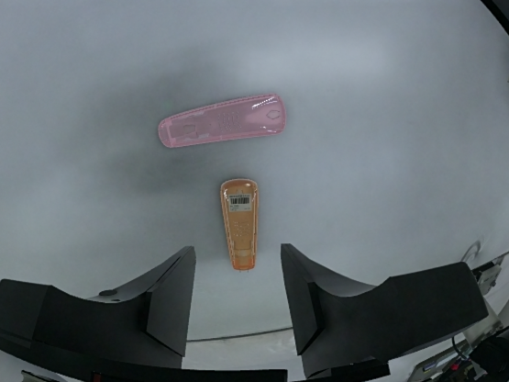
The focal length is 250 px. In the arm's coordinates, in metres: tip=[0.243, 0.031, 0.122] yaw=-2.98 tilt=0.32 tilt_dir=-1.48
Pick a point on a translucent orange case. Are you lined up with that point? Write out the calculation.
Translucent orange case: at (244, 236)
Going straight down, the gripper lands at: (239, 203)
Error right in the image ~ 0.002 m
Error up in the image ~ -0.031 m
Image right, in the arm's axes = (cos(yaw), sin(yaw)) = (cos(-2.98), sin(-2.98)) = (-0.987, -0.161)
Image up, in the arm's axes = (-sin(yaw), cos(yaw)) = (0.161, -0.987)
Move = error right * image right + error up * image up = 0.002 * (-0.987, -0.161) + (-0.031) * (0.161, -0.987) = (-0.007, 0.030) m
Target = tip + move = (0.243, 0.031) + (-0.007, 0.030) = (0.236, 0.061) m
Length of the move = sqrt((-0.007)**2 + 0.030**2) = 0.031 m
Lined up (within 0.02 m)? 0.031 >= 0.02, so no
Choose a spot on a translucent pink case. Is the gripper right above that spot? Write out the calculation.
Translucent pink case: at (250, 123)
Going straight down, the gripper lands at: (239, 203)
Error right in the image ~ 0.011 m
Error up in the image ~ 0.059 m
Image right, in the arm's axes = (cos(yaw), sin(yaw)) = (cos(-2.98), sin(-2.98)) = (-0.987, -0.161)
Image up, in the arm's axes = (-sin(yaw), cos(yaw)) = (0.161, -0.987)
Move = error right * image right + error up * image up = 0.011 * (-0.987, -0.161) + 0.059 * (0.161, -0.987) = (-0.001, -0.060) m
Target = tip + move = (0.243, 0.031) + (-0.001, -0.060) = (0.242, -0.029) m
Length of the move = sqrt((-0.001)**2 + (-0.060)**2) = 0.060 m
Lined up (within 0.02 m)? 0.060 >= 0.02, so no
